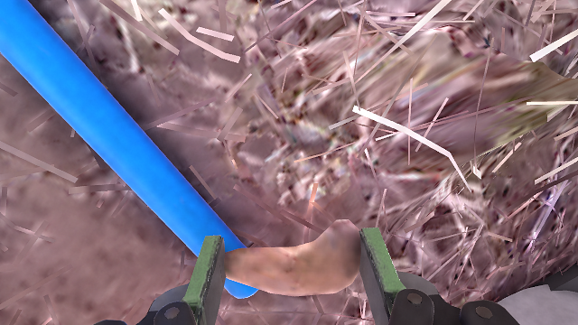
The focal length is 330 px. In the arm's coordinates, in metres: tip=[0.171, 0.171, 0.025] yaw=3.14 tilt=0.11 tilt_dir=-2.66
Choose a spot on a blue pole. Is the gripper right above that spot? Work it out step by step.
Blue pole: pixel (36, 47)
Spot straight below the gripper: (278, 181)
Offset right in the image ~ -0.113 m
Offset up in the image ~ 0.094 m
Image right, in the arm's axes = (cos(yaw), sin(yaw)) = (cos(3.14), sin(3.14)) = (-1.000, 0.002)
Image up, in the arm's axes = (-sin(yaw), cos(yaw)) = (-0.002, -1.000)
Move = offset right * image right + offset up * image up = -0.113 * (-1.000, 0.002) + 0.094 * (-0.002, -1.000) = (0.113, -0.094) m
Target = tip + move = (0.171, 0.171) + (0.113, -0.094) = (0.284, 0.077) m
Distance to move = sqrt(0.113**2 + (-0.094)**2) = 0.147 m
Lined up (within 0.02 m)? 0.147 >= 0.02, so no
